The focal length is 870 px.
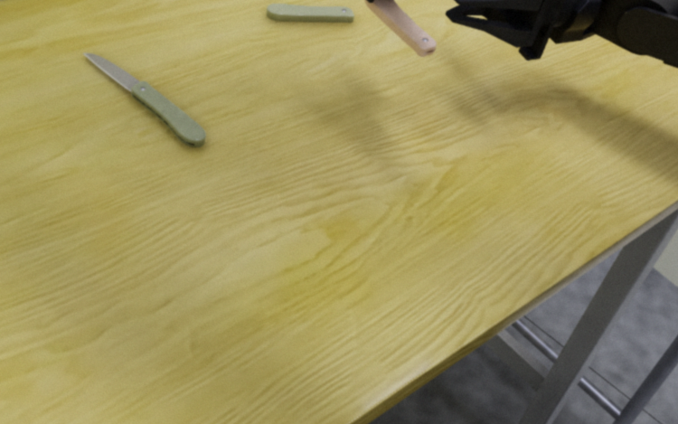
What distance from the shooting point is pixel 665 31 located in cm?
82.9

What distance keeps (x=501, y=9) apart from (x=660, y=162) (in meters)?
0.243

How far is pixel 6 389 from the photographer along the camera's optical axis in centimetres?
60.3

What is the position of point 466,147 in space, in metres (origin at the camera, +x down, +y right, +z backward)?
(-0.065, 0.129, -0.882)

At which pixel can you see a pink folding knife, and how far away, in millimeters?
(419, 37), 787 millimeters

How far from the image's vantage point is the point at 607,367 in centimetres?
167.7

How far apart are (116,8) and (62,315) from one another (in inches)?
16.58

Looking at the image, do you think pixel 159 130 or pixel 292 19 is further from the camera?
pixel 292 19

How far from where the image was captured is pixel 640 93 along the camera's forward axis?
100.7 centimetres

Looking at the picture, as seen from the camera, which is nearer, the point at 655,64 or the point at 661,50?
the point at 661,50

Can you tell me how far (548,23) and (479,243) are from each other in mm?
226

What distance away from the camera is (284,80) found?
909 millimetres

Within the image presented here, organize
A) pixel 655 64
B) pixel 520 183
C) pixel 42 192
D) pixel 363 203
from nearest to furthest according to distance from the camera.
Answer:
pixel 42 192 → pixel 363 203 → pixel 520 183 → pixel 655 64

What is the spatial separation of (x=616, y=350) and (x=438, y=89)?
3.185ft

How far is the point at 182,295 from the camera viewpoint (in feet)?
2.255

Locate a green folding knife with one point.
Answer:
[320, 15]

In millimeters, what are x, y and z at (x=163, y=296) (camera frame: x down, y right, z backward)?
(67, -138, -683)

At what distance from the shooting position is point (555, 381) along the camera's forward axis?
1.371 metres

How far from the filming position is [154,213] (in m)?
0.744
